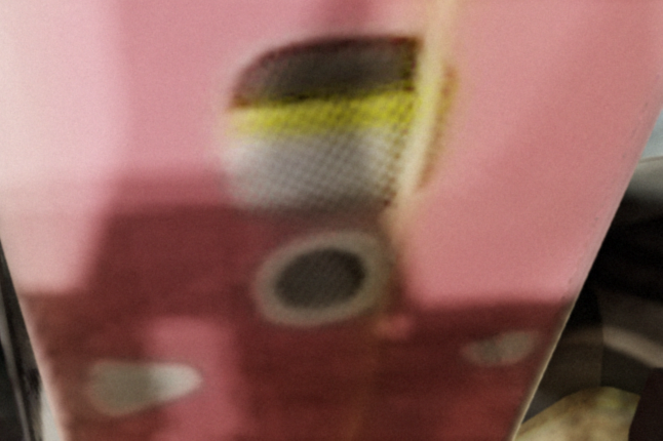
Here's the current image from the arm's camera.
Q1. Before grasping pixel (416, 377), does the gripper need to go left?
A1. no

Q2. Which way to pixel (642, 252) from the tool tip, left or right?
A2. right

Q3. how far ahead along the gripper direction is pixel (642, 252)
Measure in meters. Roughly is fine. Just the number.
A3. 0.04

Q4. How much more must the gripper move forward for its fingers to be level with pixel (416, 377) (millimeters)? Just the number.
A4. 10

